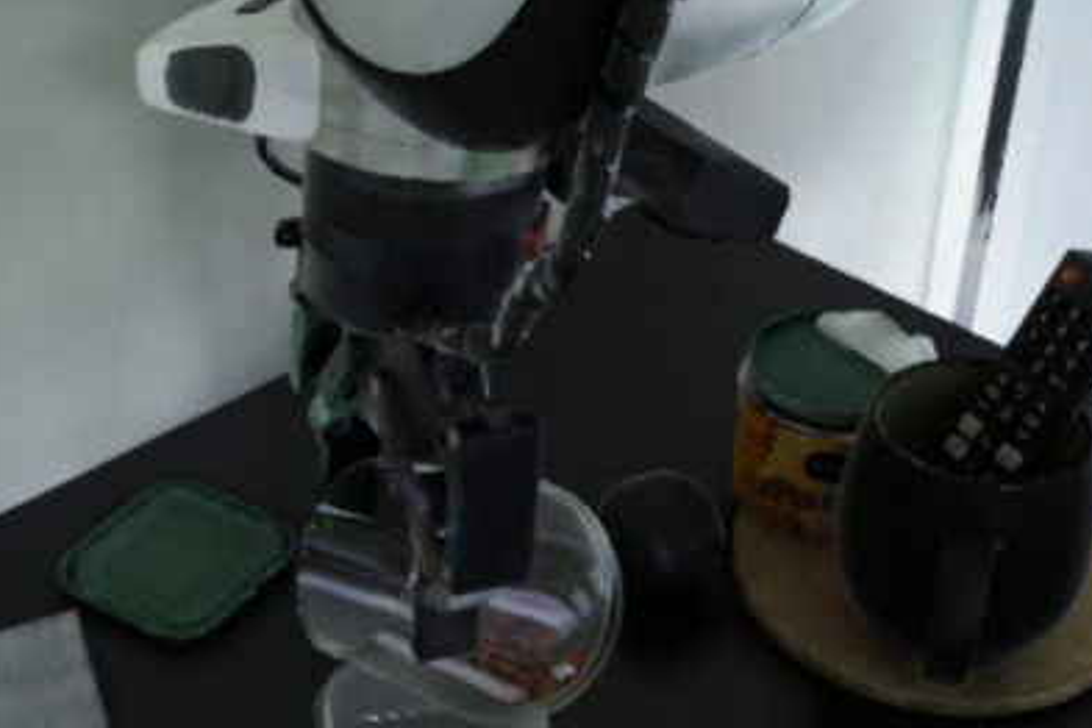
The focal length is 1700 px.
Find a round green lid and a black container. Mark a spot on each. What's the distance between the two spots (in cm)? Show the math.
Round green lid: pixel (807, 384), depth ≈ 78.5 cm
Black container: pixel (993, 571), depth ≈ 66.2 cm
Gap in the image plane ≈ 8.3 cm
Depth gap = 78.5 - 66.2 = 12.3 cm
Distance = sqrt(gap in the image plane^2 + depth gap^2) = sqrt(8.3^2 + 12.3^2) = 14.8 cm
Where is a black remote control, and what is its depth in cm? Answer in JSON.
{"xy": [1087, 326], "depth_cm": 67.0}
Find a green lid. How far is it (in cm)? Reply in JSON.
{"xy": [162, 562], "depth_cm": 78.9}
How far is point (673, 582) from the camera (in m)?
0.75
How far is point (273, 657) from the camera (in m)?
0.74
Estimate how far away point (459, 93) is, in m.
0.36
